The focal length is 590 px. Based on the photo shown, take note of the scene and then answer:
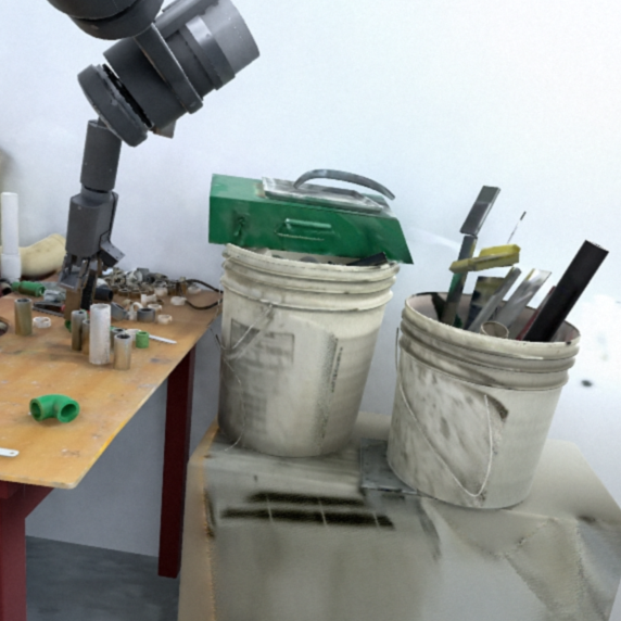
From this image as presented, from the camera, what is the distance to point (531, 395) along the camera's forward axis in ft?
2.98

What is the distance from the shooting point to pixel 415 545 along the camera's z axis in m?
1.03

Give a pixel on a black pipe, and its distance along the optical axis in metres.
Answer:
[577, 279], 0.857 metres

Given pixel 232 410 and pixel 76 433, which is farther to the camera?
pixel 232 410

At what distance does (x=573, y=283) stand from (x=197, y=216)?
0.81m

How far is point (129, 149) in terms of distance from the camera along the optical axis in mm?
1305

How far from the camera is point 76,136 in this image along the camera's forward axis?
51.57 inches

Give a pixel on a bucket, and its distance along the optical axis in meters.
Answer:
[478, 408], 0.915 meters

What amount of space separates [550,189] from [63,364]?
39.37 inches

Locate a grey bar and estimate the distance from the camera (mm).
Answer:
[534,281], 1030 mm

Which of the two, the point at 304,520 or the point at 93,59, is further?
the point at 93,59

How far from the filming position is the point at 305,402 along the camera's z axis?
104.7 centimetres

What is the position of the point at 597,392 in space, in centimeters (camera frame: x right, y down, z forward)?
(65.4, 18.6, 133.4)

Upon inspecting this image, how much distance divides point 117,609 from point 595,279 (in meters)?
1.32

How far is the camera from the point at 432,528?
40.27 inches

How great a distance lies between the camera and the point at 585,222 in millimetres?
1242

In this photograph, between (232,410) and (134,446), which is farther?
(134,446)

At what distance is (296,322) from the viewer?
99.9cm

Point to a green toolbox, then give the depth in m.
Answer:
[321,236], 1.058 m

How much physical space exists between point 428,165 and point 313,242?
359mm

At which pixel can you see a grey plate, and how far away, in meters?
(383,478), 1.044 meters

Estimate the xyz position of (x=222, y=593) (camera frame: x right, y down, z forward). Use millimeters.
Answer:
(-165, 527, 1103)
